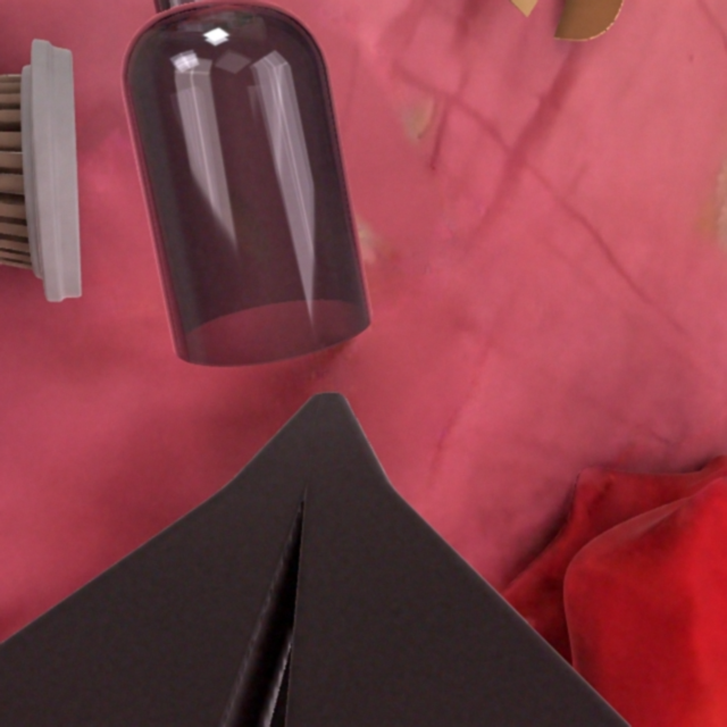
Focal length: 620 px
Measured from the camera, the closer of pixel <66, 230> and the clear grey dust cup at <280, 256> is pixel <66, 230>.
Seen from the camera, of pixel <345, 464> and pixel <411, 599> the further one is pixel <345, 464>.
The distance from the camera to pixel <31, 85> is 10.5cm.
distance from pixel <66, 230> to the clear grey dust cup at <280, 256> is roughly 4.2cm
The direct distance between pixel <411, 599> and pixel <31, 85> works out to 11.0cm.
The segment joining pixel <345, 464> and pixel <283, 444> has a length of 0.9cm.
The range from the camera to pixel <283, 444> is 6.4cm.
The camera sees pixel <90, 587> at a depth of 3.8cm.
